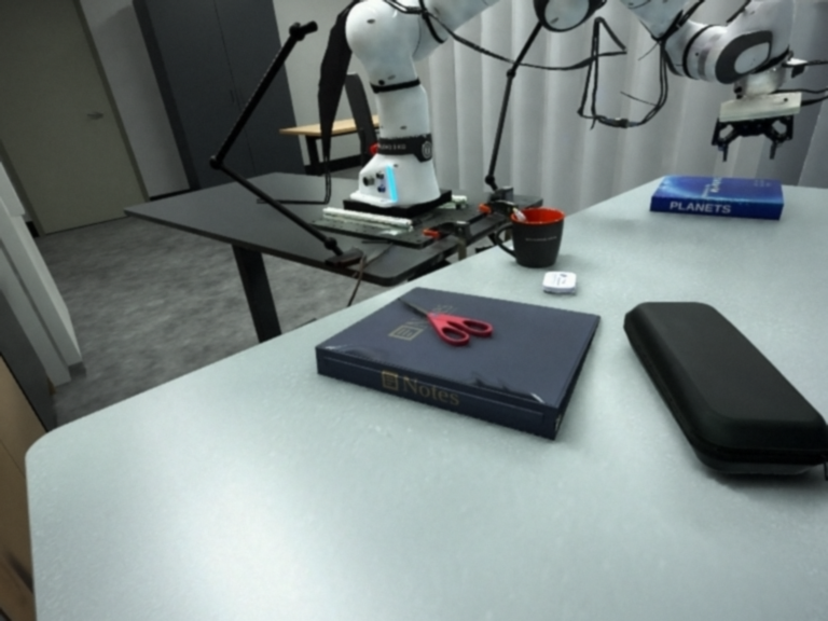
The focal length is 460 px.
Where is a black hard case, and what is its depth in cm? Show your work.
Pixel: (723, 371)
Opposite edges: (635, 306), (795, 474)
Size in the image = √((795 - 635)² + (474 - 306)²) = 232 px
Real size ≈ 21.6 cm
Distance = focal length × real size / size in the image = 460 × 21.6 / 232 = 42.8 cm
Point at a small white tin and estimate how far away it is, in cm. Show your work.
Pixel: (561, 283)
Opposite edges: (543, 282), (575, 284)
Size in the image = √((575 - 543)² + (284 - 282)²) = 32 px
Real size ≈ 4.7 cm
Distance = focal length × real size / size in the image = 460 × 4.7 / 32 = 67.6 cm
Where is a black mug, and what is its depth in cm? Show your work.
Pixel: (538, 234)
Opposite edges: (494, 233), (561, 241)
Size in the image = √((561 - 494)² + (241 - 233)²) = 67 px
Real size ≈ 11.3 cm
Distance = focal length × real size / size in the image = 460 × 11.3 / 67 = 77.6 cm
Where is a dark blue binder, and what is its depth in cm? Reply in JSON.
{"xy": [446, 377], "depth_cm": 47.6}
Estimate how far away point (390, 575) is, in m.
0.332
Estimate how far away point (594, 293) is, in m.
0.697
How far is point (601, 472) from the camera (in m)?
0.397
